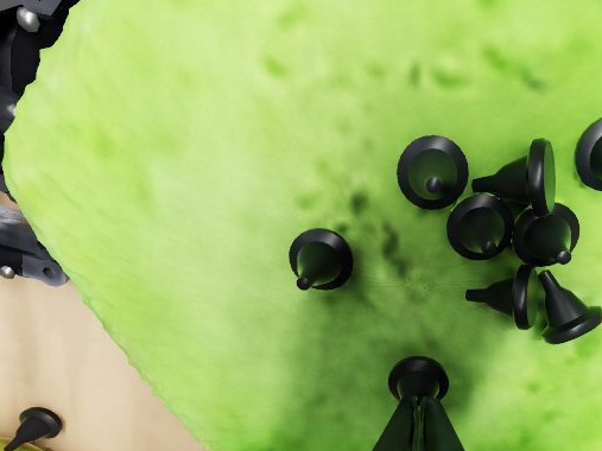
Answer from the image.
- For the spot at pixel x=69, y=404 and the black cap at x=424, y=368, which is farther from the camera?
- The spot at pixel x=69, y=404.
- The spot at pixel x=542, y=240 or the spot at pixel x=18, y=162: which one is farther away from the camera?
- The spot at pixel x=18, y=162.
- Judge whether the black funnel-shaped cone at x=426, y=177 lies more than 4 cm away from the camera.
- Yes.
- At what distance from the camera does the spot at pixel x=144, y=385 appear?
- 17.7 cm.
